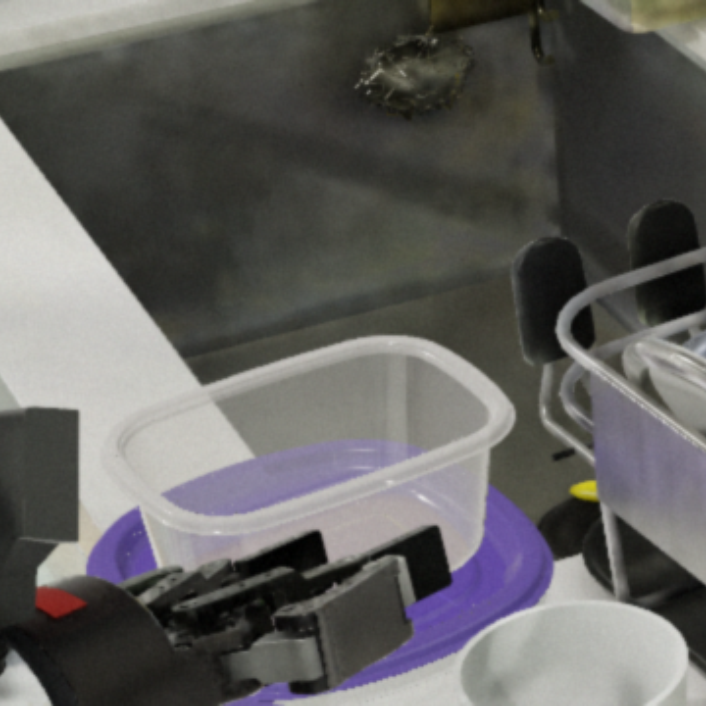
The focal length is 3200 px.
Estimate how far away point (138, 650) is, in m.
0.973
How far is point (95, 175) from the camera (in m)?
2.018
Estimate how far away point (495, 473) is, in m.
1.935
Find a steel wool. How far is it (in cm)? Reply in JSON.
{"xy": [418, 57], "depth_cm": 203.7}
